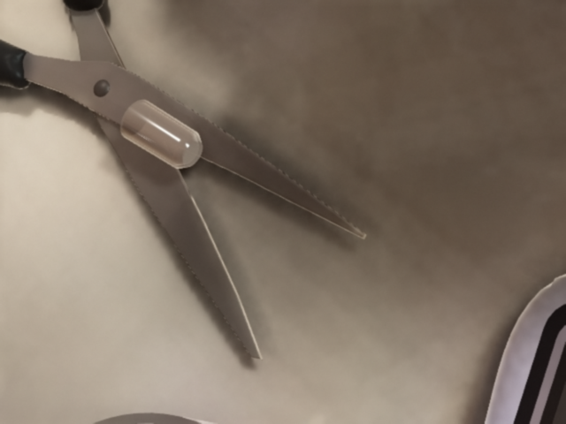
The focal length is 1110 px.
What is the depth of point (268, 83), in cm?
30.2
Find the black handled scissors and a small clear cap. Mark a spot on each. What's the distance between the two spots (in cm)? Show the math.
Black handled scissors: at (103, 90), depth ≈ 31.2 cm
Small clear cap: at (163, 138), depth ≈ 28.8 cm
Offset in the image plane ≈ 2.5 cm
Depth offset = 31.2 − 28.8 = 2.4 cm
Total distance = √(offset in the image plane² + depth offset²) = √(2.5² + 2.4²) = 3.5 cm
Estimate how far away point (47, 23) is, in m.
0.336
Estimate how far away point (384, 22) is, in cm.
29.3
